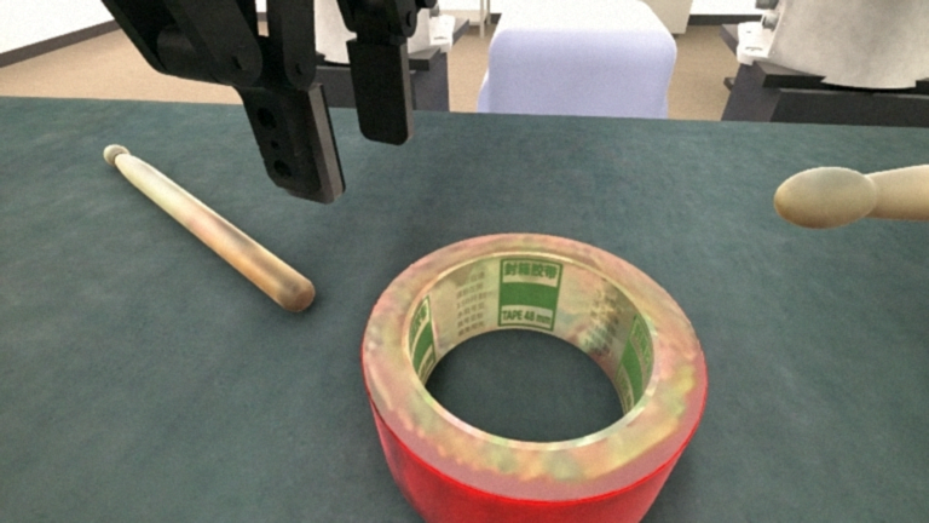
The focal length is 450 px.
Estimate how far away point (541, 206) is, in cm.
27.1
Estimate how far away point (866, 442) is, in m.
0.153
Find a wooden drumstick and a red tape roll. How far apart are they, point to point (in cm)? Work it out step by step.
Wooden drumstick: at (900, 187), depth ≈ 10.5 cm
Red tape roll: at (426, 434), depth ≈ 11.4 cm
Offset across the image ≈ 12.8 cm
Depth offset = 11.4 − 10.5 = 0.9 cm
Straight-line distance = √(offset across the image² + depth offset²) = √(12.8² + 0.9²) = 12.8 cm
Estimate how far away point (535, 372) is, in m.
0.178
